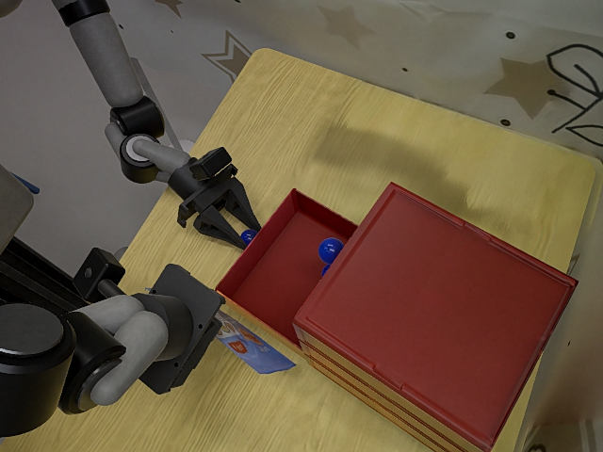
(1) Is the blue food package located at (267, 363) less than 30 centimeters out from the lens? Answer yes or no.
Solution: No.
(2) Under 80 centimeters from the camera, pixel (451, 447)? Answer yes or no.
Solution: Yes.
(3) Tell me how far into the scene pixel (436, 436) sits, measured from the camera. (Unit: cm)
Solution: 55.5 centimeters.
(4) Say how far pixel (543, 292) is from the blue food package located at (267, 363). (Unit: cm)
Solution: 29.3 centimeters.
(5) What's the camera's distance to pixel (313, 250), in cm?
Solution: 78.6 centimeters.
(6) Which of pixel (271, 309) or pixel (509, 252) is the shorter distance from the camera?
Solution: Pixel (509, 252).
